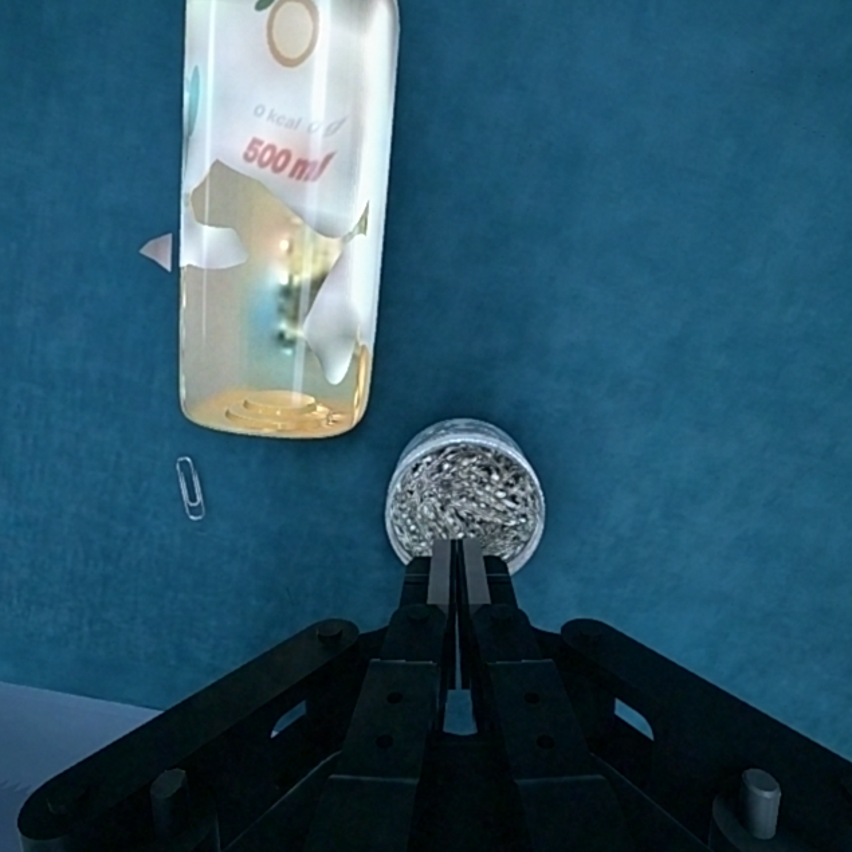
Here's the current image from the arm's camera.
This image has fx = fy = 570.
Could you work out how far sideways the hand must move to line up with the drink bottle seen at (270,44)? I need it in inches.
2.0 in to the left
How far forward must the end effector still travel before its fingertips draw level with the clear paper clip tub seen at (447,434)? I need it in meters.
roughly 0.061 m
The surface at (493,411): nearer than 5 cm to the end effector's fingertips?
no
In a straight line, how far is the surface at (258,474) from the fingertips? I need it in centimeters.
roughly 11.9 cm
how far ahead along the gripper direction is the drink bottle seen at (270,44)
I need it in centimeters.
roughly 2.3 cm
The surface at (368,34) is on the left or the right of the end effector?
left
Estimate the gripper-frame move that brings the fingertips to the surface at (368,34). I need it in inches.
1.0 in to the left; 6.0 in up; 1.2 in forward
